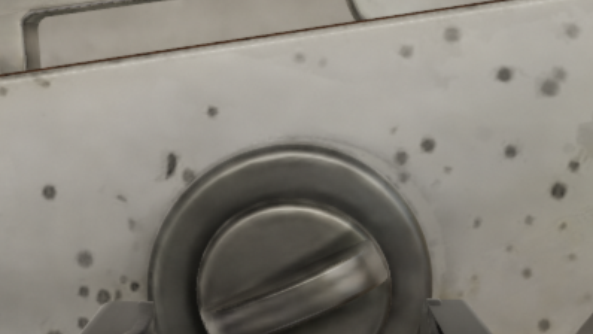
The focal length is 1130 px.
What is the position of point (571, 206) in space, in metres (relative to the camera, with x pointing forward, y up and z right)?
(0.215, -0.007, 0.052)

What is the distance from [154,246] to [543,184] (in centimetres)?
7.4

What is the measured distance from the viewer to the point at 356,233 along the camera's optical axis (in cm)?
20.3

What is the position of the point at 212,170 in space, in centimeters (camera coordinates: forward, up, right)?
(20.8, -0.1, -1.5)

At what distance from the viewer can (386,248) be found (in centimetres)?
20.9

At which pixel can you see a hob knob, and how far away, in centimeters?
(283, 272), 20.4 centimeters

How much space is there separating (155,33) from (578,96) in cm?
58.6

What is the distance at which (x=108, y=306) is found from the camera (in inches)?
5.72

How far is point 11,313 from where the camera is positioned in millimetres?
216

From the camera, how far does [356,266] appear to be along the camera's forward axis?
7.75 inches

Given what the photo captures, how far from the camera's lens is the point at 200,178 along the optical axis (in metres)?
0.209

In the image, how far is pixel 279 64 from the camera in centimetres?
21.2

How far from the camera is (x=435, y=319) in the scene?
0.137 metres

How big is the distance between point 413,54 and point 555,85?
0.090ft

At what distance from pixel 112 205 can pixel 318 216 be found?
4.0cm
